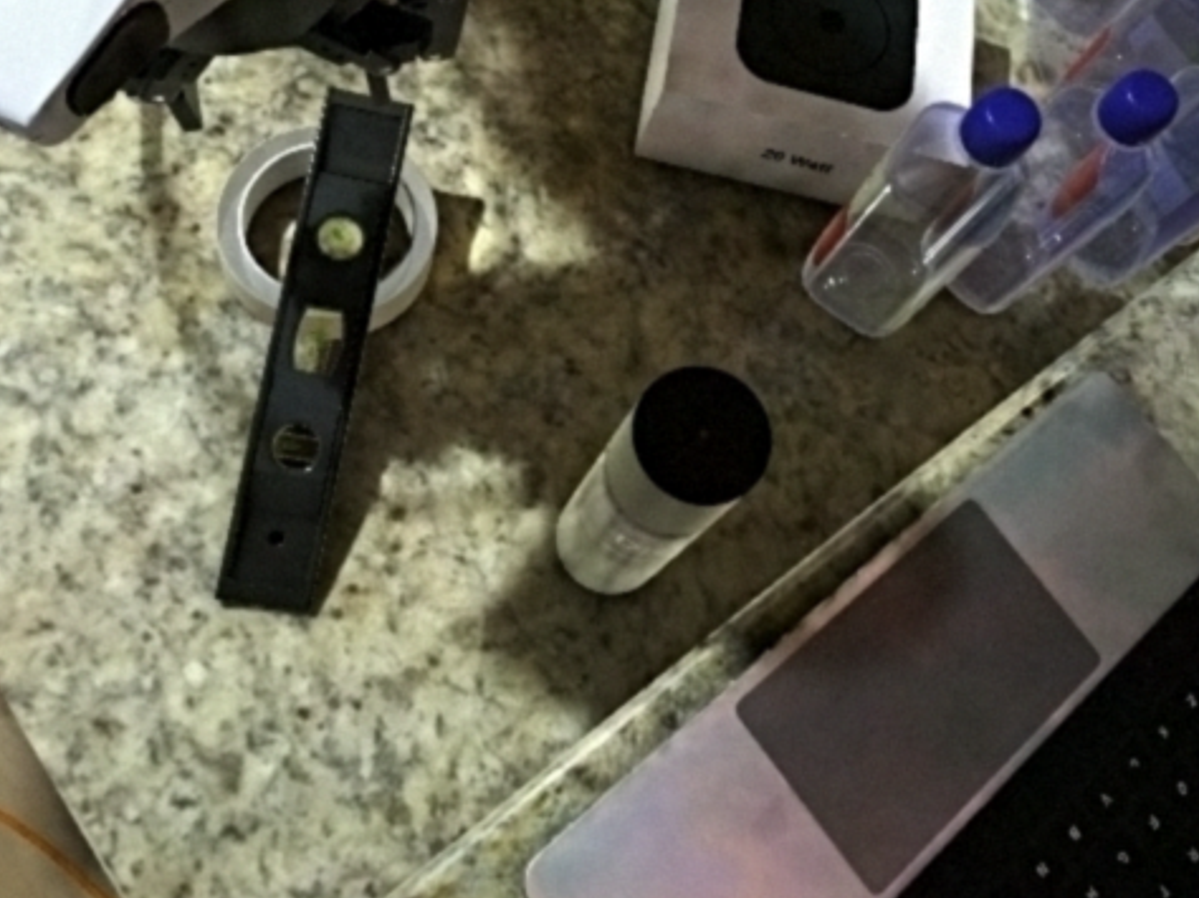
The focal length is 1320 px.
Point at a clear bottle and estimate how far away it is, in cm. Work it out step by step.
Pixel: (924, 244)
Edges: (862, 182), (966, 265)
Apparent span = sqrt((966 - 862)^2 + (265 - 182)^2) = 133 px
True span ≈ 6.2 cm
Distance = focal length * true span / apparent span = 1320 * 6.2 / 133 = 61.5 cm
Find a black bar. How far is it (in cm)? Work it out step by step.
Pixel: (365, 170)
Edges: (270, 341), (361, 360)
Apparent span = sqrt((361 - 270)^2 + (360 - 341)^2) = 93 px
True span ≈ 3.9 cm
Distance = focal length * true span / apparent span = 1320 * 3.9 / 93 = 55.4 cm
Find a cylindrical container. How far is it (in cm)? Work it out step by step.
Pixel: (595, 547)
Edges: (574, 493), (659, 569)
Apparent span = sqrt((659 - 574)^2 + (569 - 493)^2) = 114 px
True span ≈ 4.8 cm
Distance = focal length * true span / apparent span = 1320 * 4.8 / 114 = 55.6 cm
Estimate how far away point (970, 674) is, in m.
0.50
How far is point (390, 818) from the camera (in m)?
0.55
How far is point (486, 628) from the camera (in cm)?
58.8
